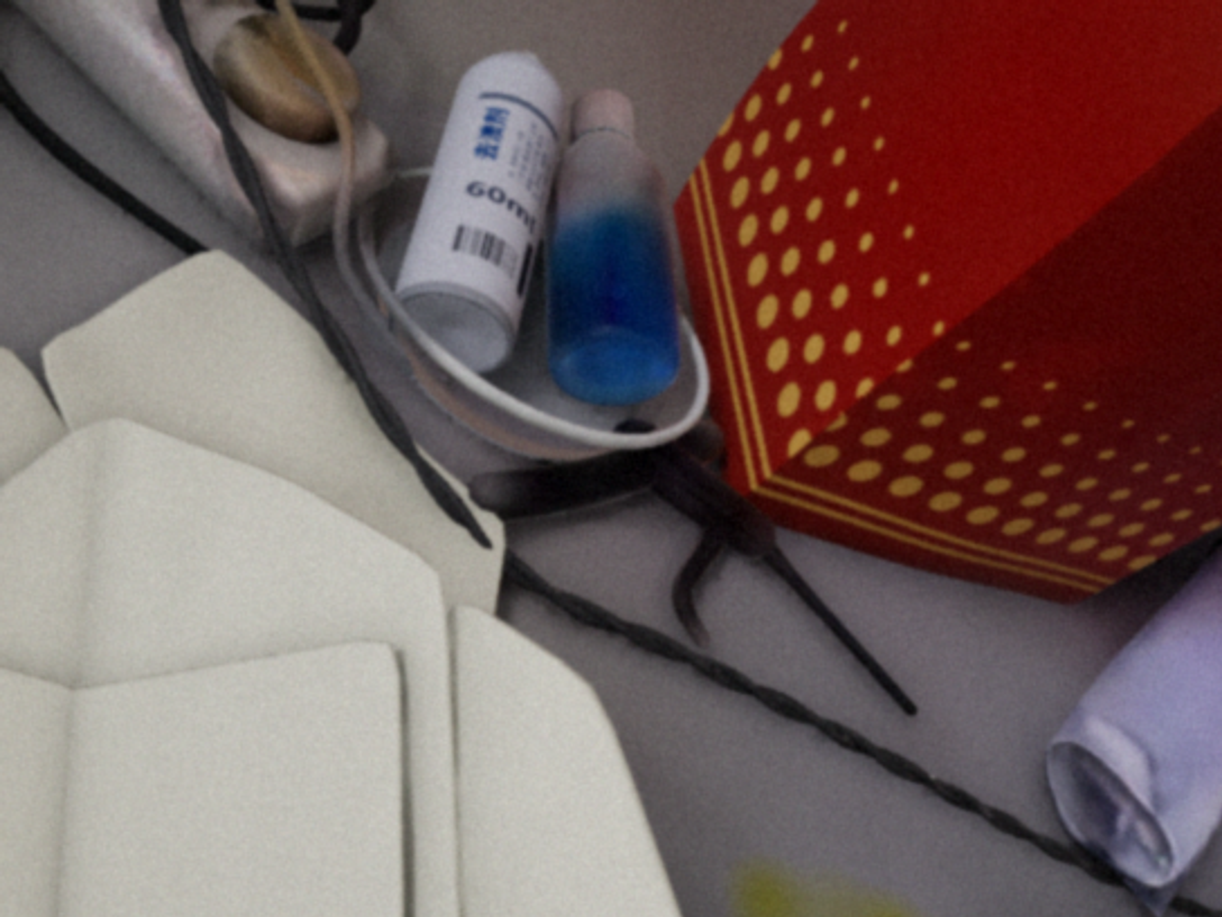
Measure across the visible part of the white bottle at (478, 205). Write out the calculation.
Physical size ≈ 3.8 cm
Opposite edges: (425, 192), (543, 222)
Apparent size = sqrt((543 - 425)^2 + (222 - 192)^2) = 122 px
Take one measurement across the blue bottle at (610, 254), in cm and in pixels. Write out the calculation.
Physical size ≈ 9.8 cm
Opposite edges: (607, 130), (614, 406)
Apparent size = sqrt((614 - 607)^2 + (406 - 130)^2) = 276 px
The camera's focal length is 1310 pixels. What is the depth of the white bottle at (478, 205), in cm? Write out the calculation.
Depth = focal length * physical size / apparent size = 1310 * 3.8 / 122 = 40.8 cm
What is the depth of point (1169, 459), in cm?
47.4
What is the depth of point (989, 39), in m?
0.41
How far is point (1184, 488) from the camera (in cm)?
49.7
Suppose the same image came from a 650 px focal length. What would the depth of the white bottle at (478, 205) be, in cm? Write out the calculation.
Depth = focal length * physical size / apparent size = 650 * 3.8 / 122 = 20.2 cm
